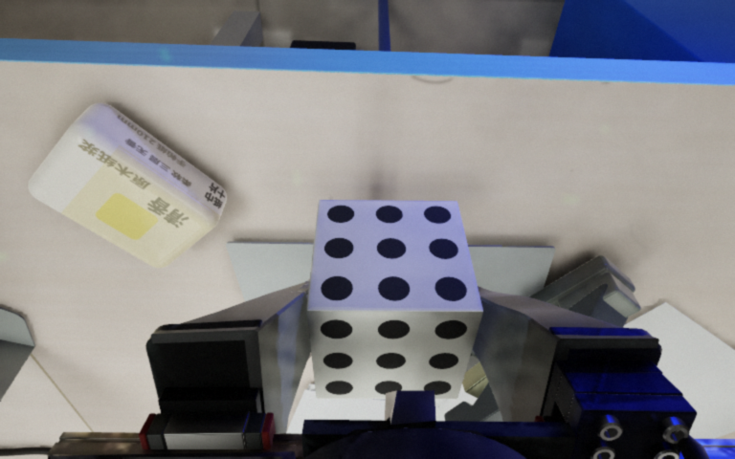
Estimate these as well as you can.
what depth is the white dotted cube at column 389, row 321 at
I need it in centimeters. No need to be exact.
Roughly 15 centimeters.
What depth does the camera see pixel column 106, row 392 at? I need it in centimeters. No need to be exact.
37 centimeters or so.
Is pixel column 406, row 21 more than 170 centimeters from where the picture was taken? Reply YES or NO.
NO
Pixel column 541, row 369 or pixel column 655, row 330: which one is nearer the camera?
Should be pixel column 541, row 369.
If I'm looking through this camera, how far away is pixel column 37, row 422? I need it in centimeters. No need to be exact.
It's about 41 centimeters away.
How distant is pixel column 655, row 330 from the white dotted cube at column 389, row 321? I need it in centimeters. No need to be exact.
The distance is about 23 centimeters.
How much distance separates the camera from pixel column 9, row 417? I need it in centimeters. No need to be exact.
About 40 centimeters from the camera.
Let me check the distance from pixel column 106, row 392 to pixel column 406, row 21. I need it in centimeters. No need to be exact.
Somewhere around 80 centimeters.
